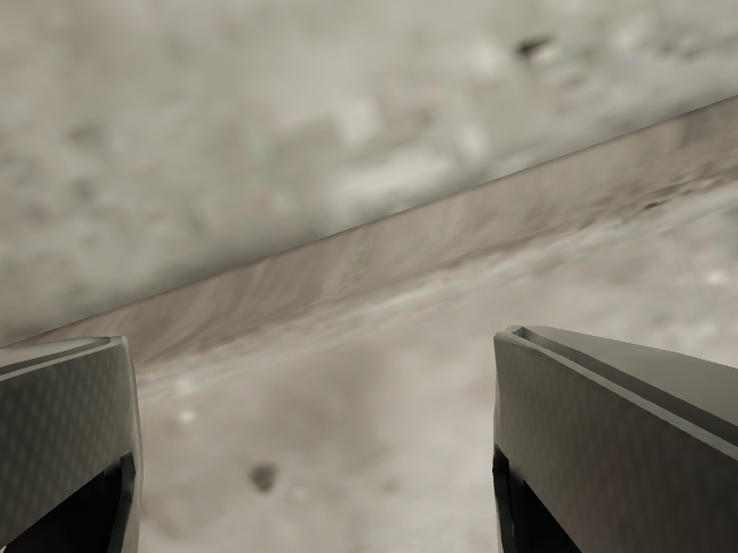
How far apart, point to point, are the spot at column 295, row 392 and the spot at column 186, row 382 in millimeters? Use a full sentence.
Taking depth into account, the spot at column 295, row 392 and the spot at column 186, row 382 are 15 millimeters apart.
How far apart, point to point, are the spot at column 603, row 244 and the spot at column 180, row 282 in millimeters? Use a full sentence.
Taking depth into account, the spot at column 603, row 244 and the spot at column 180, row 282 are 76 millimeters apart.
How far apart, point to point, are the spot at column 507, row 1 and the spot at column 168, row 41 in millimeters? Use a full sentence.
Taking depth into account, the spot at column 507, row 1 and the spot at column 168, row 41 are 52 millimeters apart.
